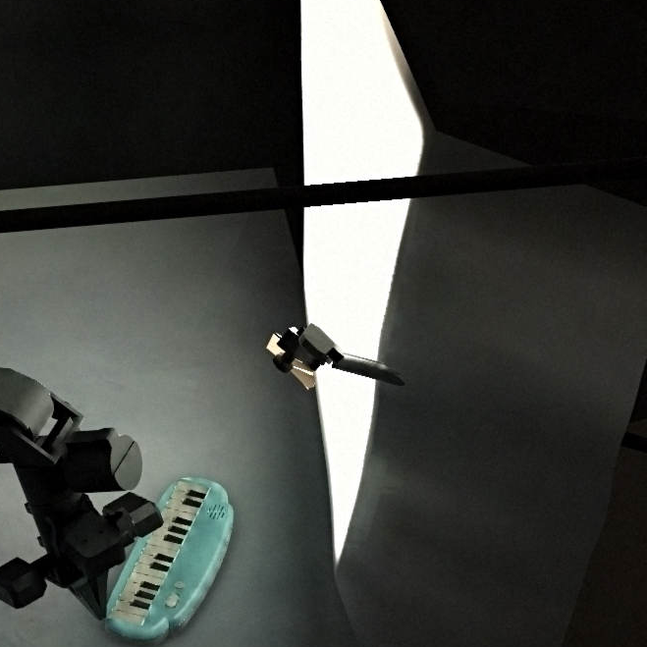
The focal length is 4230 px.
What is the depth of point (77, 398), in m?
4.683
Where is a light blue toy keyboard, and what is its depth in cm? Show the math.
Position in the image: (162, 570)
Edge pixels: (135, 545), (211, 584)
Apparent size = √((211 - 135)² + (584 - 545)²) = 85 px
True size ≈ 9.6 cm
Distance = focal length × true size / apparent size = 4230 × 9.6 / 85 = 477.7 cm
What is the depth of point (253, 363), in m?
4.723
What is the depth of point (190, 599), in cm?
441.9
